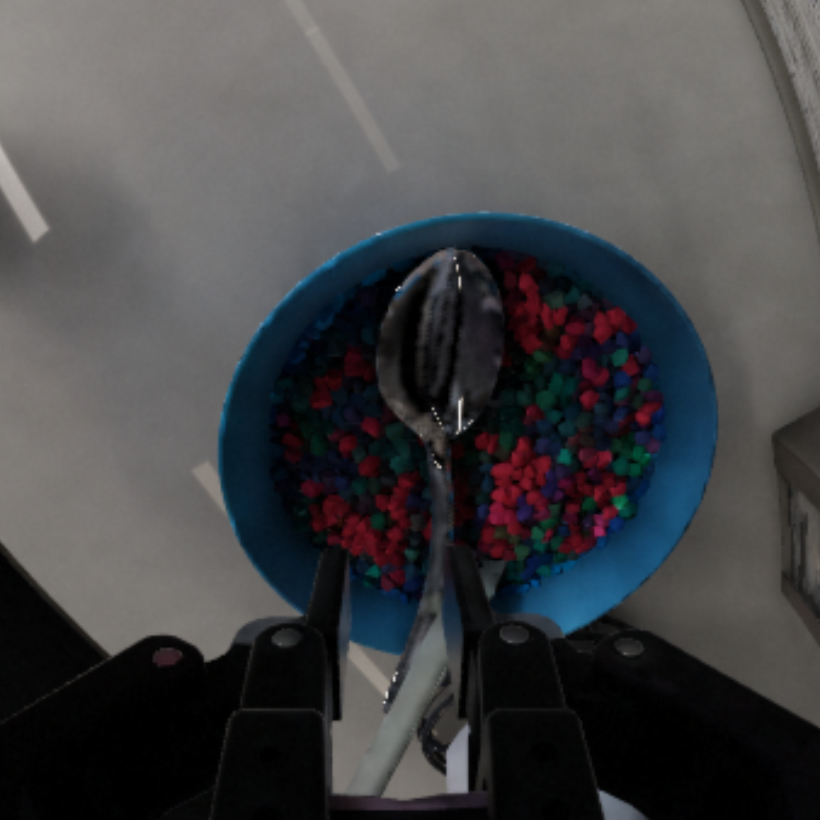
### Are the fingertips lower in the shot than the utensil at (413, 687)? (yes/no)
No.

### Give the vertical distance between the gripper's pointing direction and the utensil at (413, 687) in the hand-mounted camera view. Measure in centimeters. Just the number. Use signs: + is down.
6.8

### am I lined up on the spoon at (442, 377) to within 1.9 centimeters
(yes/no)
No.

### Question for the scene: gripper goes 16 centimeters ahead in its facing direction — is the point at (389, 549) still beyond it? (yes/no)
No.

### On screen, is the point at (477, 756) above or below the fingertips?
Below.

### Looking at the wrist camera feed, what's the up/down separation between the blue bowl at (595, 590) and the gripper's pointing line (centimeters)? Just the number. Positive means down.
4.9

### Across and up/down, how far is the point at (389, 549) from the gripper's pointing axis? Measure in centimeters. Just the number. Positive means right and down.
-0.1, 3.2

